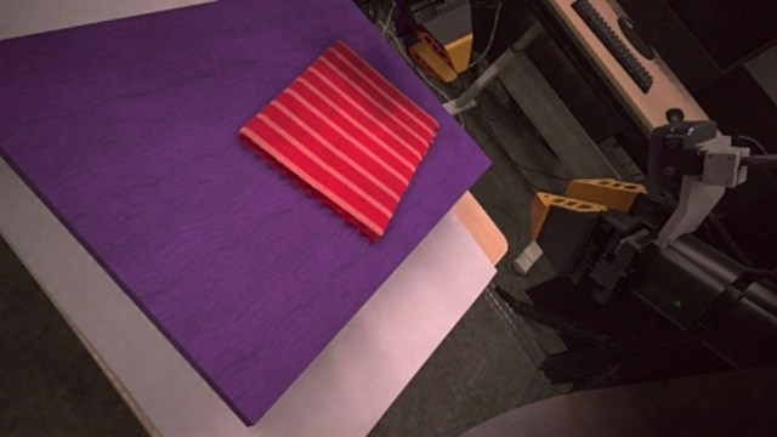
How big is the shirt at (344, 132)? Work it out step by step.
True size ≈ 17.0 cm
Endpoints: (286, 87), (408, 182)
Size in the image = sqrt((408 - 286)^2 + (182 - 87)^2) = 155 px
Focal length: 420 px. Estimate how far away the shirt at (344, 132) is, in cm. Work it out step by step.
Distance from the camera = focal length * true size / size in the image = 420 * 17.0 / 155 = 46.1 cm
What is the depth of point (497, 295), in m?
1.573
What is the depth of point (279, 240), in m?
0.383
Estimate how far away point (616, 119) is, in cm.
106.4
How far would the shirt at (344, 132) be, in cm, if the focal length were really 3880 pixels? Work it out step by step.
Distance from the camera = focal length * true size / size in the image = 3880 * 17.0 / 155 = 425.5 cm
